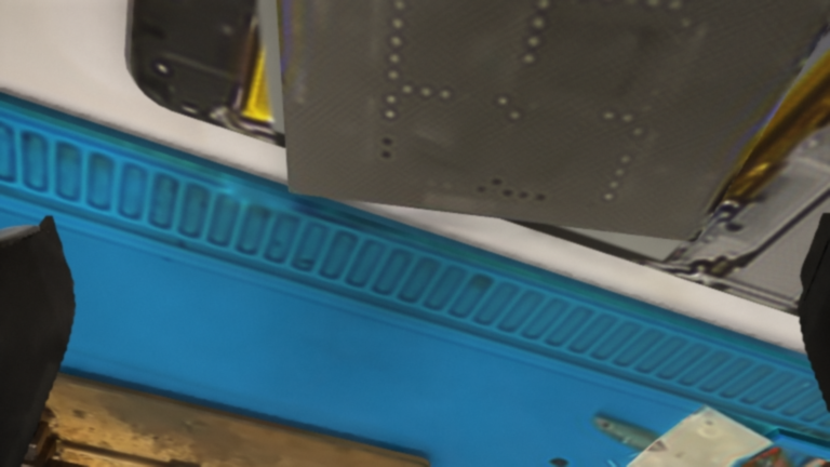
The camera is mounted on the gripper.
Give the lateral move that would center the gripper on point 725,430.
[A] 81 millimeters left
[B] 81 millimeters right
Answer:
[B] 81 millimeters right
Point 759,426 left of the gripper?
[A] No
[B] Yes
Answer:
[A] No
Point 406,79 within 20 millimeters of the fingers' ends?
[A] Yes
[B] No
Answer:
[B] No
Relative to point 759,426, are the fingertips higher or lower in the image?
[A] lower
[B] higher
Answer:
[B] higher
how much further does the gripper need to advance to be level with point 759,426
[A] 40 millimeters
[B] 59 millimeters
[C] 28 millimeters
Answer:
[B] 59 millimeters
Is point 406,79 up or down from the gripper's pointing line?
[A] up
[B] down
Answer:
[A] up
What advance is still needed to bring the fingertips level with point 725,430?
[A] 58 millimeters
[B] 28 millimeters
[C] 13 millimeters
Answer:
[A] 58 millimeters
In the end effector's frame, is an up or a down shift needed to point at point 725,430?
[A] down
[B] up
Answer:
[A] down
